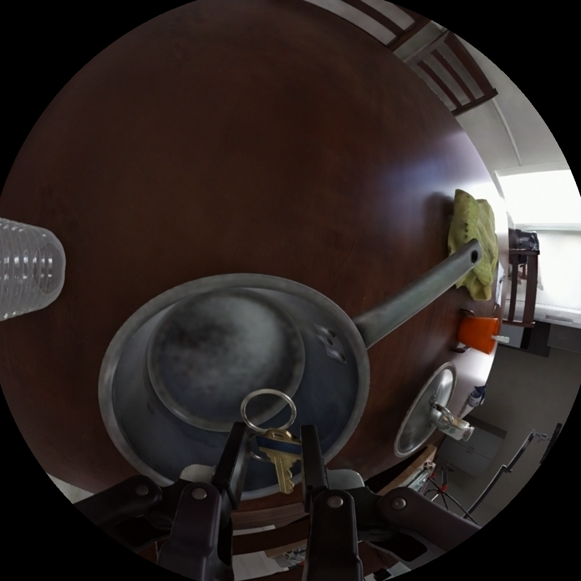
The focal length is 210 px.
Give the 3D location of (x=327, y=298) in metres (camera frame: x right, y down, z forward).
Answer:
(0.017, 0.004, 0.098)

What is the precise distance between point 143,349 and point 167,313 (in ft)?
0.105

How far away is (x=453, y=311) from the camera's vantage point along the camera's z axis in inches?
12.68

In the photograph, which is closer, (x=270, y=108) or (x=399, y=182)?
(x=270, y=108)

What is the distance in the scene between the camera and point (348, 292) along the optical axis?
0.207m

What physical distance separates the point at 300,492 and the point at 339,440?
236mm

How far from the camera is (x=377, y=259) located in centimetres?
22.0

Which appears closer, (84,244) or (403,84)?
(84,244)

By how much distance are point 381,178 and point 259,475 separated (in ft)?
1.060

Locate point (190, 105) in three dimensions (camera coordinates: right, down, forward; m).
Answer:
(-0.092, -0.170, 0.125)

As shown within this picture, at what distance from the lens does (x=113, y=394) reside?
0.066 m

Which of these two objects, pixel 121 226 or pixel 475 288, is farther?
pixel 475 288

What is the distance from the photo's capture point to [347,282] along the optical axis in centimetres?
20.5

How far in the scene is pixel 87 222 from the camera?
0.347ft

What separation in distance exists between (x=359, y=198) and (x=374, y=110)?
0.166 m

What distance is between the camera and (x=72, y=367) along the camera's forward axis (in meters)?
0.105

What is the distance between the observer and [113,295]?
0.122 m
